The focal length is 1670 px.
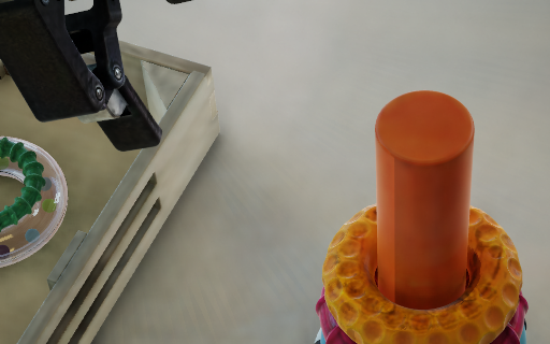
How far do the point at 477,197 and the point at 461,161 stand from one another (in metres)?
0.229

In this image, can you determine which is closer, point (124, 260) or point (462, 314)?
point (462, 314)

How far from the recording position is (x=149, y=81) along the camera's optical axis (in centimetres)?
89.2

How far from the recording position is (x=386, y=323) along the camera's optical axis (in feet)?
2.364

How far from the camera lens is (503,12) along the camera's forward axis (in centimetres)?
97.8

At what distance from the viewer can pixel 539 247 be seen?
86.7cm

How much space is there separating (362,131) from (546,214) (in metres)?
0.114

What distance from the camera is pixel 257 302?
0.856 m

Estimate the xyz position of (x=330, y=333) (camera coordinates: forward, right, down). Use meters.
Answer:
(0.750, 0.025, 0.073)

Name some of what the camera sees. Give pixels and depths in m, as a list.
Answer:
- ring holder [432,206]: 0.679 m
- green ring [32,196]: 0.867 m

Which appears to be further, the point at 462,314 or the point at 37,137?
the point at 37,137

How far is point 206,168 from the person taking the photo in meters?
0.915

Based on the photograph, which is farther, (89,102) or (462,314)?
(462,314)

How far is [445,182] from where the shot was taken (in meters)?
0.669

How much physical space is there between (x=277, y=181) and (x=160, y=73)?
0.284ft

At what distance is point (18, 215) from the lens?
861 millimetres

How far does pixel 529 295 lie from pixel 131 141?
0.250m

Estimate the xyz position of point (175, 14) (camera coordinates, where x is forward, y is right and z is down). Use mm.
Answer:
(993, -59, -94)
